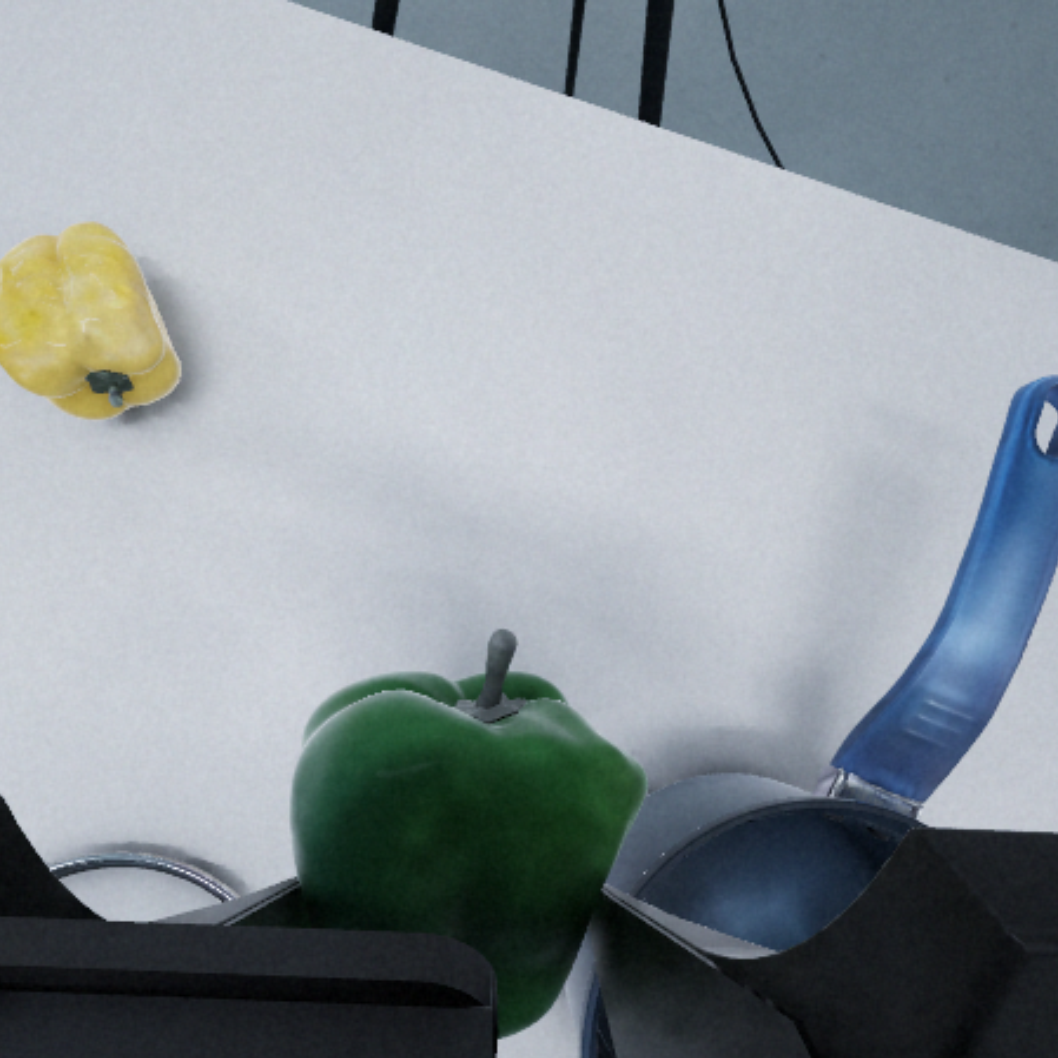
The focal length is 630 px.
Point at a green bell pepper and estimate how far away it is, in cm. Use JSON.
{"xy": [394, 755], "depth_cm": 11.7}
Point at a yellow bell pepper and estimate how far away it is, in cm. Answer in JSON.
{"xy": [88, 316], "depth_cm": 25.4}
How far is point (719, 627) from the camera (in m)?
0.313
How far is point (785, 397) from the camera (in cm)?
32.9
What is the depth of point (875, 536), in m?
0.320
